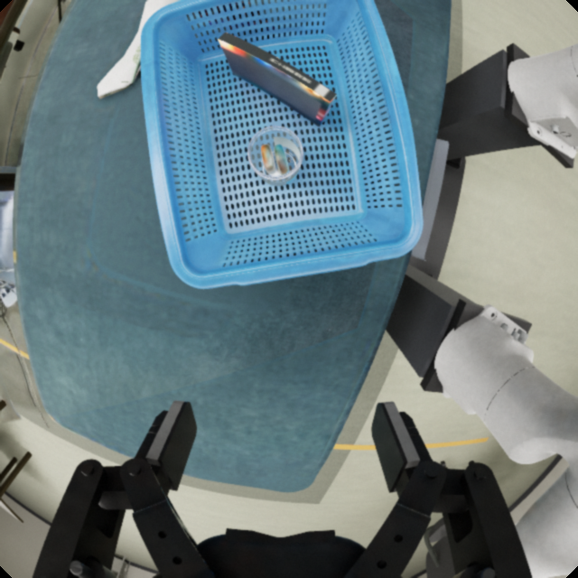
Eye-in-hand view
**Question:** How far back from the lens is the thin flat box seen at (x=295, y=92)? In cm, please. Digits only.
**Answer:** 24.6

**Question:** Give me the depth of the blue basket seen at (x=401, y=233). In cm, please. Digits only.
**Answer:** 27.1

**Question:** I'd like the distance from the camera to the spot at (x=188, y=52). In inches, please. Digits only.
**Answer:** 9.9

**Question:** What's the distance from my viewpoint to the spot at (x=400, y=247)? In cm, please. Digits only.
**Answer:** 26.7

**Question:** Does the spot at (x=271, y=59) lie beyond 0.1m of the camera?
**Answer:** Yes

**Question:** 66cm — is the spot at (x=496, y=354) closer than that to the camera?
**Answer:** Yes

